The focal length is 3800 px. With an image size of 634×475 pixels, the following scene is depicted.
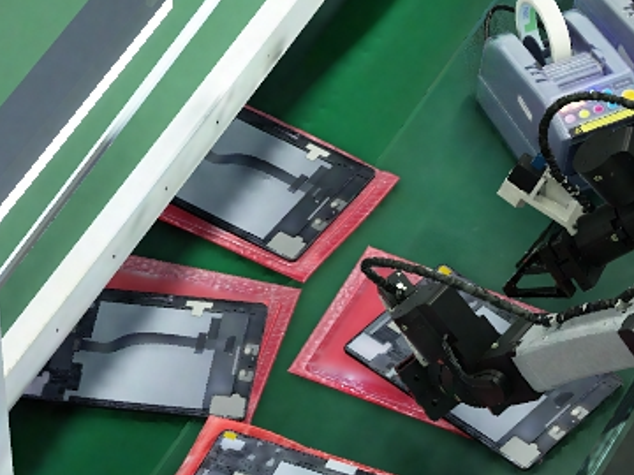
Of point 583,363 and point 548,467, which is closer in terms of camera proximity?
point 583,363

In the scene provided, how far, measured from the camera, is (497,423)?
3.928 m

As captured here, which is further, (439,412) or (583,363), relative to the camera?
(439,412)

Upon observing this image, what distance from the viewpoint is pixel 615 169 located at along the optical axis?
3.834m

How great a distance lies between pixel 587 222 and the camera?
391.1 centimetres

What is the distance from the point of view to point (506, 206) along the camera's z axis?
4148 mm

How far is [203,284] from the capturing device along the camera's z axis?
13.346ft

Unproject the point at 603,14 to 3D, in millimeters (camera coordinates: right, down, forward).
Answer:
(316, -246, 4191)

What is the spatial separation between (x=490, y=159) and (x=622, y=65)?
0.197 m

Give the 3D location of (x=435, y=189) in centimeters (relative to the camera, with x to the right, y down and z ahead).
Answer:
(13.0, -5.3, 416.7)

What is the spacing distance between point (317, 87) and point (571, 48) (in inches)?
11.97

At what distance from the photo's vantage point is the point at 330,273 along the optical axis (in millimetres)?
4083

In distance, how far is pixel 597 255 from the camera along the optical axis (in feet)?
12.830

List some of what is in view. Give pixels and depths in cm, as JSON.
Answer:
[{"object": "red padded mat", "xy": [339, 231], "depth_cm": 411.6}, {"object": "white tape roll", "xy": [541, 6], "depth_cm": 411.4}]

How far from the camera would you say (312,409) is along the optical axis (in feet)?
12.973

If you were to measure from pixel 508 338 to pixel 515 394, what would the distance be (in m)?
0.054

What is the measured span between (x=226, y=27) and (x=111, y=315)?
0.482 m
